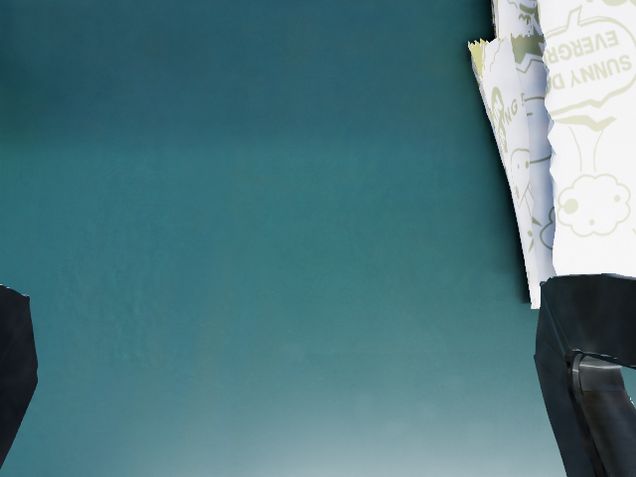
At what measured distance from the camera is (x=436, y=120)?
0.302 metres

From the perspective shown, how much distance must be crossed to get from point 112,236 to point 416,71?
0.168 meters

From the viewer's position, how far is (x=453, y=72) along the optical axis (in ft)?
1.002

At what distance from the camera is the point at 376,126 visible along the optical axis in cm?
30.1

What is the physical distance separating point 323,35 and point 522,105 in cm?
10.2

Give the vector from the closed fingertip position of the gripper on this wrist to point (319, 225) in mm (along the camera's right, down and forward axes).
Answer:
(6, -21, 201)

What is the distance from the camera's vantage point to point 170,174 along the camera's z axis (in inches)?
11.61

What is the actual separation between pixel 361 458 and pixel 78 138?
0.659ft

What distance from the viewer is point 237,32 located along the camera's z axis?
1.002 ft

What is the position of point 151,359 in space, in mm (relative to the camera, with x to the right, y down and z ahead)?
(-76, 55, 283)

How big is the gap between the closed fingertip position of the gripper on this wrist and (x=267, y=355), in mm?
197

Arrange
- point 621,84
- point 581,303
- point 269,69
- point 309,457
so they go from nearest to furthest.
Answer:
point 581,303, point 621,84, point 309,457, point 269,69

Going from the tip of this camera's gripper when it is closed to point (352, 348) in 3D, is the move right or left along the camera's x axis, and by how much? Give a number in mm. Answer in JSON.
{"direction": "right", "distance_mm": 21}

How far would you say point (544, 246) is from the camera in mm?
279

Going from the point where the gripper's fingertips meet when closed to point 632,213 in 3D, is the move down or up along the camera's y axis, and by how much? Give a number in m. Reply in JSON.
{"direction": "up", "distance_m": 0.025}

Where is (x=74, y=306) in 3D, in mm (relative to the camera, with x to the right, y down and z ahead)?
(-113, 32, 285)

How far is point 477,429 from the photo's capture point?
0.282 m

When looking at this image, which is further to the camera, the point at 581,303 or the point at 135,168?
the point at 135,168

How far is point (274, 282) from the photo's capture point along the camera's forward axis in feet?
0.948

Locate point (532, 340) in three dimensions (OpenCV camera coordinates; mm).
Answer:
(100, 48, 288)

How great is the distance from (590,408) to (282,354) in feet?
0.708

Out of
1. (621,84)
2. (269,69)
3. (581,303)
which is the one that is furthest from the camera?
(269,69)

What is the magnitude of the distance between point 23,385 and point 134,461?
0.207 meters

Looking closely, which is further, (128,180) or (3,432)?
(128,180)

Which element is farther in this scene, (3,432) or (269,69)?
(269,69)

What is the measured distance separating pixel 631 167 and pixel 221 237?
0.598ft

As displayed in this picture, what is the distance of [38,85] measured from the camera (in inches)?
11.78
